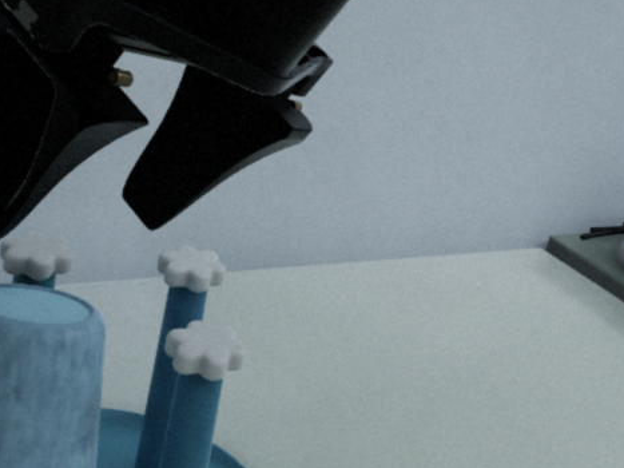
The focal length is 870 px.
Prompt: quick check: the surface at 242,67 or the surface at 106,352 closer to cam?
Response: surface at 242,67

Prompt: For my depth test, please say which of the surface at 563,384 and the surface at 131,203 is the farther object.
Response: surface at 563,384

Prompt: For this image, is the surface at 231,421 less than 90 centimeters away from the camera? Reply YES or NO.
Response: YES

